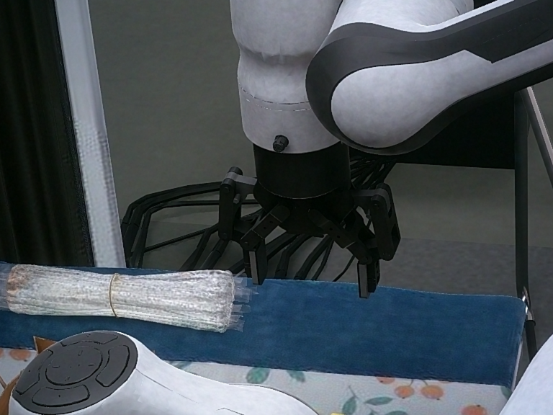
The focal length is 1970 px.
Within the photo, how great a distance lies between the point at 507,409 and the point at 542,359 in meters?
0.03

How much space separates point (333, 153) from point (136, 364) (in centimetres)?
50.9

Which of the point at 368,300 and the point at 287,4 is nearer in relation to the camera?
the point at 287,4

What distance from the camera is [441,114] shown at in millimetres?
1362

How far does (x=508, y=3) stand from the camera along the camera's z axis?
1.33 meters

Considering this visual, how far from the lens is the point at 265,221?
158.5 centimetres

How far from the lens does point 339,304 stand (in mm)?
2069

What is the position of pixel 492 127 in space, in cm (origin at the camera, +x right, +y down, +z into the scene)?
(37.5, -13.8, 340.9)

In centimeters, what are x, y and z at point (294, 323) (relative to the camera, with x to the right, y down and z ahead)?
(1.9, 12.0, 205.1)

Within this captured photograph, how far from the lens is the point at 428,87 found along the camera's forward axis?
134.8 cm

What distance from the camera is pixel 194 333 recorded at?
2.05 m

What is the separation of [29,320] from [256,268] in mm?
529

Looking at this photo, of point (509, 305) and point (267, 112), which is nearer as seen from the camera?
point (267, 112)

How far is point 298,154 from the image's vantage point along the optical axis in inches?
59.48

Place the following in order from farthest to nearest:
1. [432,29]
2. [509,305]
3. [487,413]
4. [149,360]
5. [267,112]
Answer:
[509,305] > [487,413] > [267,112] > [432,29] > [149,360]

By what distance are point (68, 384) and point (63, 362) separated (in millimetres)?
14

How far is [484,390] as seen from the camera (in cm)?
194.4
